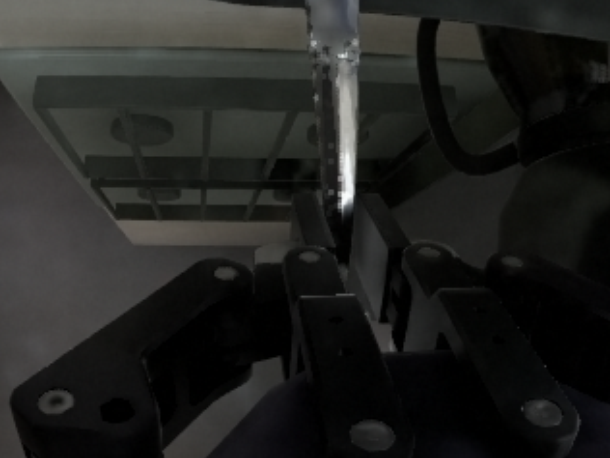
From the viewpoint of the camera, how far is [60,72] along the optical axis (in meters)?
0.55

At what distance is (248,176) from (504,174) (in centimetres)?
41.6

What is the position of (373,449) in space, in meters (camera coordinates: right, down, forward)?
(0.009, 0.028, 0.070)

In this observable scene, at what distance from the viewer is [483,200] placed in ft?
2.15

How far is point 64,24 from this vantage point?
466 mm

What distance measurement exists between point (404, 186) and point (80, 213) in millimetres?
1322

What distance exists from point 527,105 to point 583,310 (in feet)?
0.74

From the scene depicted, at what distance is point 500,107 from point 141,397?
0.64 meters

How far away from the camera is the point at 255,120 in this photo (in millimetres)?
726

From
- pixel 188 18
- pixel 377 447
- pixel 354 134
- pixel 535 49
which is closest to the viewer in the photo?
pixel 377 447

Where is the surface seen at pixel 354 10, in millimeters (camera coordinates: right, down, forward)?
(15, -64, 161)

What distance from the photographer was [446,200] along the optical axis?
0.75m

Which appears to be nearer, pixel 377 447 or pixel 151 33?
pixel 377 447

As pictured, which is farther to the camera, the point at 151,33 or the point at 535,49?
the point at 151,33

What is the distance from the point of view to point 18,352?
70.06 inches

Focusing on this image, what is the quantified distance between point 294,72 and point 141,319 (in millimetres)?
518

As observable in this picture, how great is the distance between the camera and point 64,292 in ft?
6.05

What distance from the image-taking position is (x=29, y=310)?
1811 millimetres

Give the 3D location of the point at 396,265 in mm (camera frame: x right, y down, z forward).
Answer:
(22, 9, 135)

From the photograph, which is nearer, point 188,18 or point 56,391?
point 56,391

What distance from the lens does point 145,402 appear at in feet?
0.27

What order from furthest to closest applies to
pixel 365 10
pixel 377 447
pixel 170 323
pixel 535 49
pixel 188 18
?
1. pixel 188 18
2. pixel 535 49
3. pixel 365 10
4. pixel 170 323
5. pixel 377 447

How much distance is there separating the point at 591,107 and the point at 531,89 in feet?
0.13
